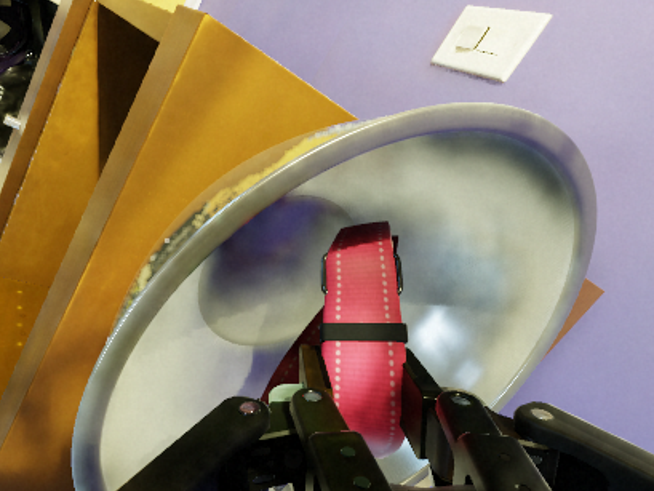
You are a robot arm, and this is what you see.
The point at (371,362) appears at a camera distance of 6.0 in.
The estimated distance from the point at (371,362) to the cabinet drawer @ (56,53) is 18.4 in.
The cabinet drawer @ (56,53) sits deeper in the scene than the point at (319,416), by 12.6 in.
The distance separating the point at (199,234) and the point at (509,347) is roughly 7.1 in.
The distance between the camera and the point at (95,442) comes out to 4.0 in.
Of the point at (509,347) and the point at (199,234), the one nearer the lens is the point at (199,234).
